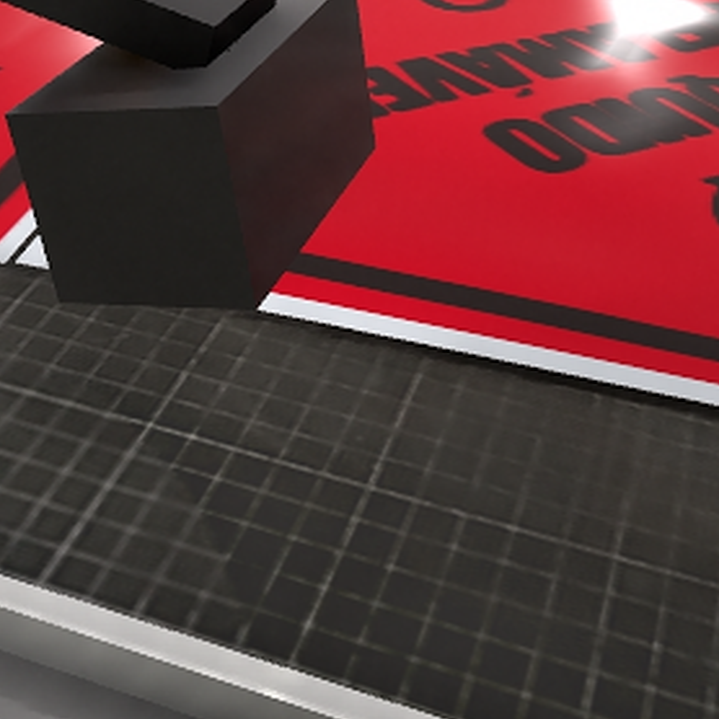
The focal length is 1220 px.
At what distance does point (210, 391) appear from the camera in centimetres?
27.6

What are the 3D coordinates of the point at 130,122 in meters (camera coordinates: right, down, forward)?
(-0.022, -0.023, 0.118)

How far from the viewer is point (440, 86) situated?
0.410 m

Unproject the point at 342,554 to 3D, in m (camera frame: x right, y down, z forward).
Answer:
(-0.003, 0.038, 0.239)

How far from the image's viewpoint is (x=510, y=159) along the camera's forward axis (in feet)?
1.220

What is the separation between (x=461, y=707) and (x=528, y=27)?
12.17 inches

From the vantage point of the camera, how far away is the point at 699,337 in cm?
30.5

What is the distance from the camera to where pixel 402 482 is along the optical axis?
0.846 ft

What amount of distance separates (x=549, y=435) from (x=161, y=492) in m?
0.087

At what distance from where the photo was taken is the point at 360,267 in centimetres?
31.6

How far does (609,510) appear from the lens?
10.13 inches

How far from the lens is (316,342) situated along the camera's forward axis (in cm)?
29.5

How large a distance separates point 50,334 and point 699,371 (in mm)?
153

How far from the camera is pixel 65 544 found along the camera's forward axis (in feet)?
0.767

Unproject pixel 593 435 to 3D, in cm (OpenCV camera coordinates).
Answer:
(5.1, 1.7, 27.6)

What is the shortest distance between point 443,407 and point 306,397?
0.102 feet

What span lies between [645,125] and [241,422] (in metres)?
0.191
